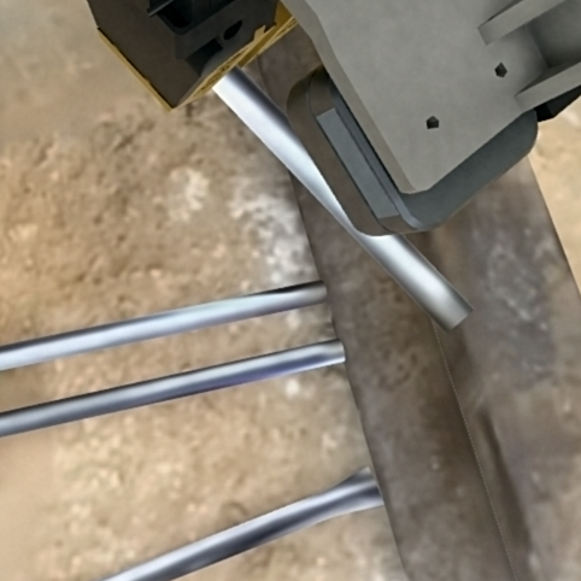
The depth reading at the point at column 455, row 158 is 15.1 cm.
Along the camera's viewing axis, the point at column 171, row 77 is 19.7 cm out.
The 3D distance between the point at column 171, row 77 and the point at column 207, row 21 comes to 4.4 cm.
